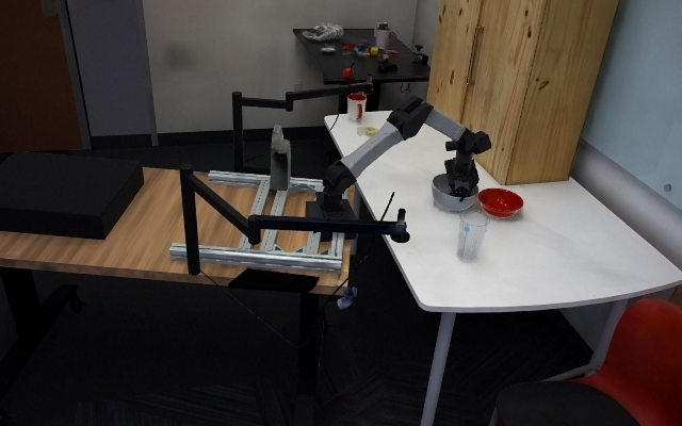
(1) what is distance of the clear drinking glass located at (475, 233) to the camera
In metres, please.
Solution: ~1.83 metres
(2) Need to know if the white jug located at (385, 34) is further from the camera than the point at (119, 384).
Solution: Yes
(3) Which sits in front relative to the camera, the point at (368, 144) or the red bowl located at (496, 208)?
Solution: The point at (368, 144)
(4) If I drew a straight line from the white jug located at (385, 34) to the clear drinking glass located at (475, 233), how long would it be? In metres, please.
Solution: ~2.04 metres
